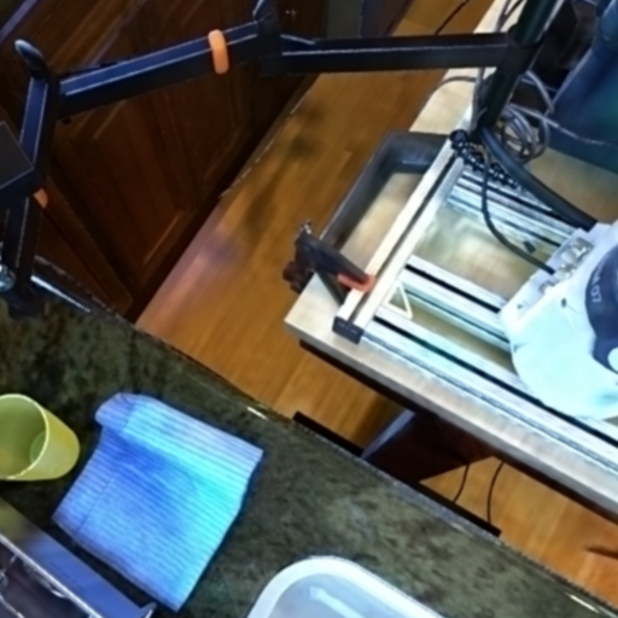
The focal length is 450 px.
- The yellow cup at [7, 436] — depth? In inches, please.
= 15.2
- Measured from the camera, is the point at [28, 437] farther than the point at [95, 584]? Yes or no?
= yes
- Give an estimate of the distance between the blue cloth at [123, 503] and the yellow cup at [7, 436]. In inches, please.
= 5.2
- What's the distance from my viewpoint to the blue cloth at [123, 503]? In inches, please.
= 15.3
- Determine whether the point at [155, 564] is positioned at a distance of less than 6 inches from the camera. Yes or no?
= no
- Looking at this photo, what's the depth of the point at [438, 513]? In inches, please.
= 16.2
